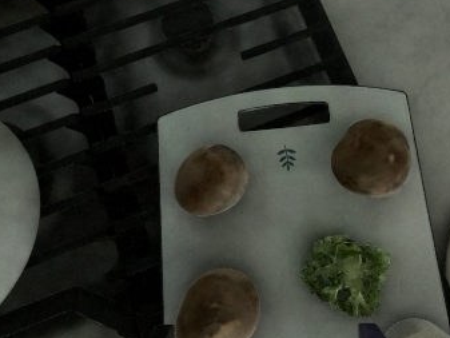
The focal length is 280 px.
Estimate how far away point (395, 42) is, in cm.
30.9
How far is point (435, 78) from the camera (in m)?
0.302
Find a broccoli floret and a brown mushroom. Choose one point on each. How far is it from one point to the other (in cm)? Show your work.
Broccoli floret: at (345, 270), depth ≈ 18.8 cm
Brown mushroom: at (379, 148), depth ≈ 18.6 cm
Offset in the image plane ≈ 8.4 cm
Depth offset = 18.8 - 18.6 = 0.2 cm
Straight-line distance = √(offset in the image plane² + depth offset²) = √(8.4² + 0.2²) = 8.4 cm
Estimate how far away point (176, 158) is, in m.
0.234
